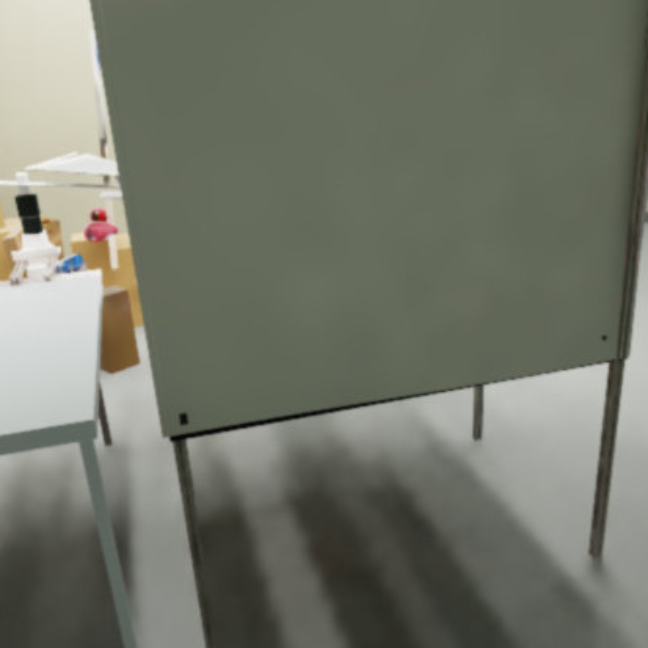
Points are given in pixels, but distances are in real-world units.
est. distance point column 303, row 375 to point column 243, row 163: 0.5 m.
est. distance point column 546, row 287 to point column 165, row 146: 1.0 m.
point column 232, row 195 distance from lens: 1.5 m.
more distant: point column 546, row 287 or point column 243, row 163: Point column 546, row 287.
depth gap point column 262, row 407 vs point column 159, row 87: 0.3 m.
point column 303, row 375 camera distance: 1.7 m.
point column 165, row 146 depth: 1.5 m.
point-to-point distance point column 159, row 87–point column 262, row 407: 0.8 m.
